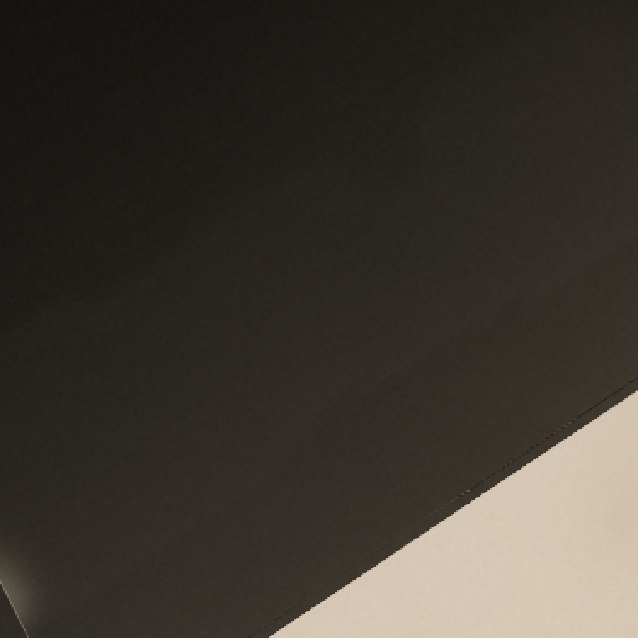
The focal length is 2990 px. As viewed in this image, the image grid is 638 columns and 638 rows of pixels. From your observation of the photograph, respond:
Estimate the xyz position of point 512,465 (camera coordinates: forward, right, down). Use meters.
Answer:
(5.060, 0.328, 0.248)

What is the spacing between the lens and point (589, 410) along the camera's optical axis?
16.665 feet

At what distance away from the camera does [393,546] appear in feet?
16.47

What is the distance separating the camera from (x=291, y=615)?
4.98 metres

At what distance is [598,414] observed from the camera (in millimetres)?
5112

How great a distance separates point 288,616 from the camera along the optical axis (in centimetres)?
497.7

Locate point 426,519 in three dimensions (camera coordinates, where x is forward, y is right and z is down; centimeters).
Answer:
(501.5, 18.0, 33.7)

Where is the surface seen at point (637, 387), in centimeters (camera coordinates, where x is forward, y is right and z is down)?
(512.4, 54.5, 11.7)

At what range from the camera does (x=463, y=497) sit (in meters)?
5.04

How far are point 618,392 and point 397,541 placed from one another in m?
0.46

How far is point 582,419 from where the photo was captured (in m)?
5.09

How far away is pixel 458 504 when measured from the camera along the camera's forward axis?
198.70 inches

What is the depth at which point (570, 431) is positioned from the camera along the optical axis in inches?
200.68
